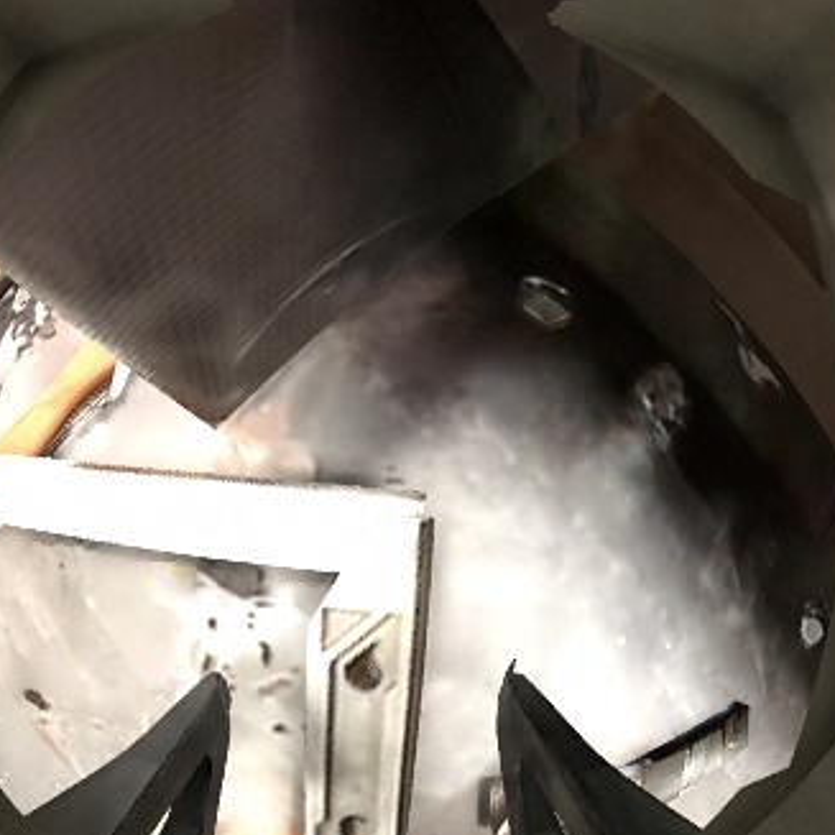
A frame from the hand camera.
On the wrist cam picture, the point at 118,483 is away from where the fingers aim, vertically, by 2.7 cm up.
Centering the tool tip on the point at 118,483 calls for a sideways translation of 8.1 cm left.
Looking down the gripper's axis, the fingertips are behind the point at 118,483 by 5.3 cm.
